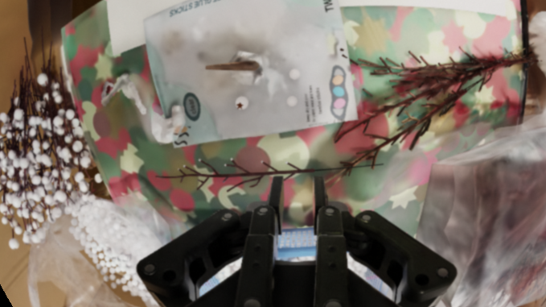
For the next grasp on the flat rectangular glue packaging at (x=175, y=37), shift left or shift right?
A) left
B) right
A) left
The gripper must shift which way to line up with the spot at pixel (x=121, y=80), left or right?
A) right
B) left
B) left
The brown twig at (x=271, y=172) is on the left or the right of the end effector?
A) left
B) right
A) left
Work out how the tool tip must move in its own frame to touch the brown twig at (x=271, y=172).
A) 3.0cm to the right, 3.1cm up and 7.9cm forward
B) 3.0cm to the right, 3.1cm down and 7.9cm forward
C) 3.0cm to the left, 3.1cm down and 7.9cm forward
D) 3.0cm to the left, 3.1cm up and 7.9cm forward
C) 3.0cm to the left, 3.1cm down and 7.9cm forward
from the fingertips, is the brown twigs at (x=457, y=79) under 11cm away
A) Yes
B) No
B) No
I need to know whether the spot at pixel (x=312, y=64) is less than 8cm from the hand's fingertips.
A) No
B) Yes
A) No
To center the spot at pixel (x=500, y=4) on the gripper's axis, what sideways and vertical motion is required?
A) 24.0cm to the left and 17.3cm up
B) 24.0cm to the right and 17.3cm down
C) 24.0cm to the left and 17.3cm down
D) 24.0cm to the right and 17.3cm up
D) 24.0cm to the right and 17.3cm up
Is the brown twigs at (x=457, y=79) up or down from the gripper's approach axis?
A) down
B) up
B) up
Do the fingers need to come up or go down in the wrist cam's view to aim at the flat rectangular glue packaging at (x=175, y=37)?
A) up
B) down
A) up
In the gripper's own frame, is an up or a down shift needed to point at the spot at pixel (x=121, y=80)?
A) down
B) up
B) up
